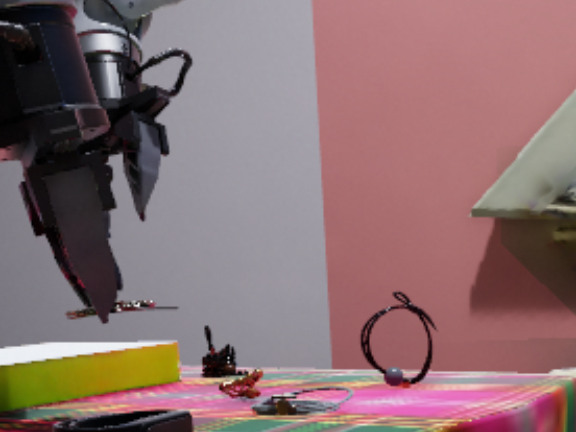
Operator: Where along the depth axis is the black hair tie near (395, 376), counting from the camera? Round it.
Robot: 59 cm.
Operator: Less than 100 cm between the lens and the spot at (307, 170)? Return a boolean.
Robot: False
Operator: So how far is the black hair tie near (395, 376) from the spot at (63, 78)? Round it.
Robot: 28 cm.
